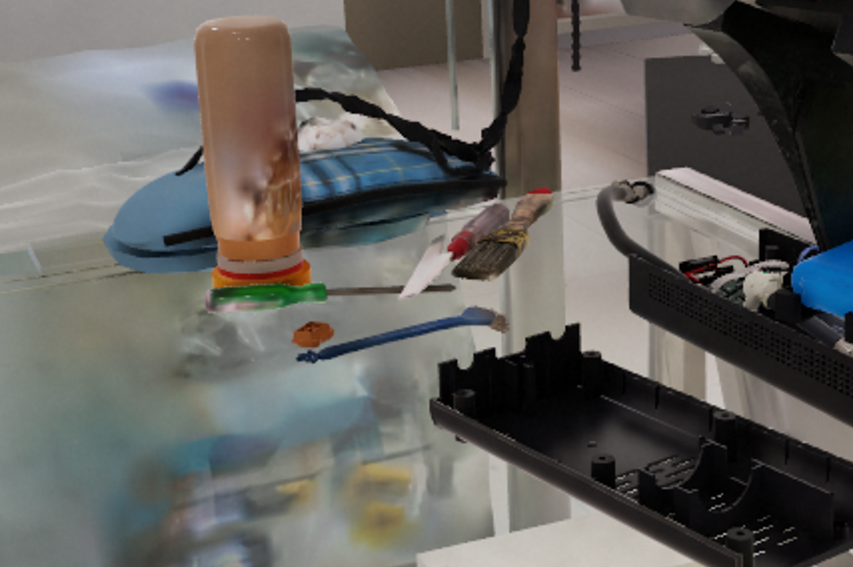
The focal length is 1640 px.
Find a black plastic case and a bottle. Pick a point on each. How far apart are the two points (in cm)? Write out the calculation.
Black plastic case: pixel (518, 402), depth ≈ 70.3 cm
Bottle: pixel (246, 220), depth ≈ 85.6 cm
Difference in the image plane ≈ 15.2 cm
Depth difference = 85.6 - 70.3 = 15.3 cm
Distance = √(difference in the image plane² + depth difference²) = √(15.2² + 15.3²) = 21.6 cm
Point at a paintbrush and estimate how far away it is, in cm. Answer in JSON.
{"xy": [498, 244], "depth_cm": 91.2}
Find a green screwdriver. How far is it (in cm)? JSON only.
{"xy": [232, 296], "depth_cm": 85.1}
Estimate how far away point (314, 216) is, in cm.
92.6
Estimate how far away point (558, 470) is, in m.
0.621
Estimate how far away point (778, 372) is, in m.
0.709
